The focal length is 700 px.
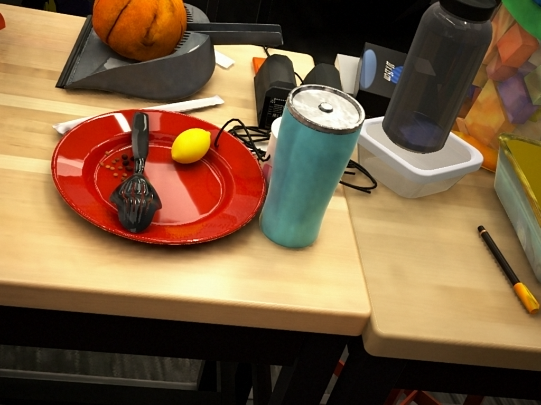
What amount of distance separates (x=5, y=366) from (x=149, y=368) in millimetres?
352

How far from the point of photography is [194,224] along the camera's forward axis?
2.660ft

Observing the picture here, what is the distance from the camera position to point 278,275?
79.9 cm

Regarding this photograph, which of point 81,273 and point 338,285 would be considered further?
point 338,285

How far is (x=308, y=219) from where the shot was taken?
0.810m

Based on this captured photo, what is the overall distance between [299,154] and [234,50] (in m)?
0.490

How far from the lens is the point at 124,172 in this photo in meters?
0.871

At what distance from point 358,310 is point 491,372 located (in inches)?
7.63

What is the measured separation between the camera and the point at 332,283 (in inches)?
31.79

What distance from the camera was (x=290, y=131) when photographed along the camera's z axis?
2.438 feet

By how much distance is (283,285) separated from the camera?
31.07 inches

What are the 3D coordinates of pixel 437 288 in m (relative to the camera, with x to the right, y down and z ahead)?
(0.199, 0.103, 0.841)

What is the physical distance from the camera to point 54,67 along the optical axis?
102.3cm

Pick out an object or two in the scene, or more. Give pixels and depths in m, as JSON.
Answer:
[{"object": "teal cup", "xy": [304, 197], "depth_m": 0.784}, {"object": "dark water bottle", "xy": [410, 116], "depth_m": 0.912}, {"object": "grey dustpan", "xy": [195, 64], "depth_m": 1.012}]

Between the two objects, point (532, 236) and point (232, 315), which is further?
point (532, 236)

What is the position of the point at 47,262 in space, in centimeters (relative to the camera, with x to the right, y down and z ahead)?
(-23.4, 6.4, 73.8)

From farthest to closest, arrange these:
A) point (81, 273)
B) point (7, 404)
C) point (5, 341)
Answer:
point (7, 404), point (5, 341), point (81, 273)

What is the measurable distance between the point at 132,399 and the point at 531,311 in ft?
2.722
